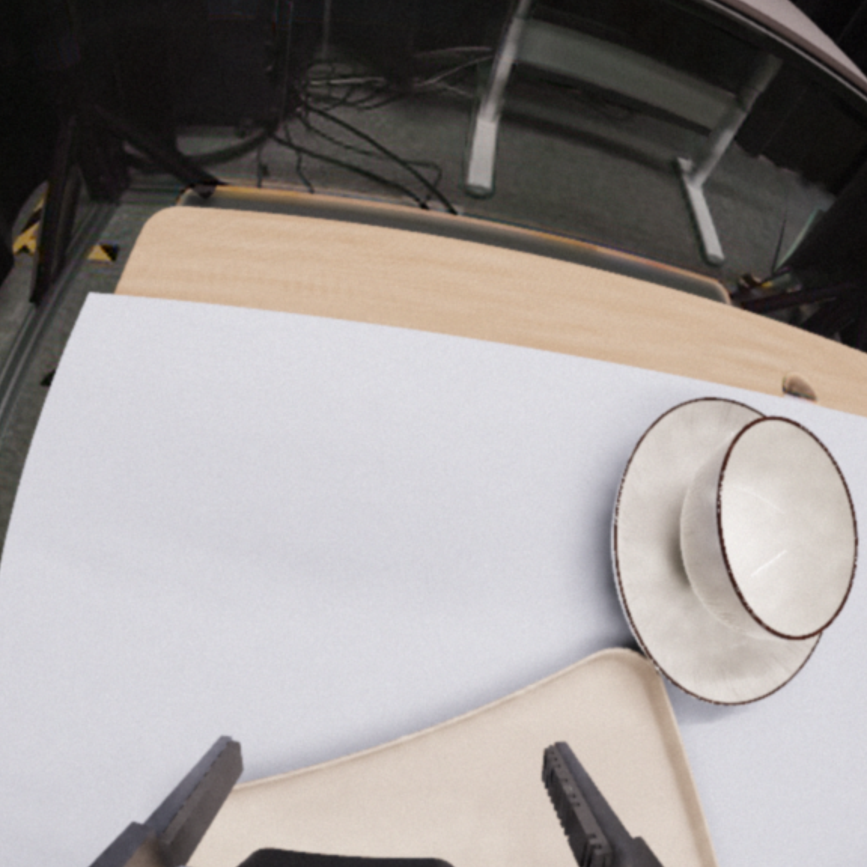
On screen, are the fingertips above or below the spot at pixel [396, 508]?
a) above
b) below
b) below
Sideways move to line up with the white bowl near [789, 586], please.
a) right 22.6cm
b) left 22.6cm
a) right 22.6cm
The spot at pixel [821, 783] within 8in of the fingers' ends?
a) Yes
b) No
b) No
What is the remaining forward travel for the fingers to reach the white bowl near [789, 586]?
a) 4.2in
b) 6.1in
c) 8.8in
a) 4.2in
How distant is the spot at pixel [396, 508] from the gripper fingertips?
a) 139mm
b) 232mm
a) 139mm
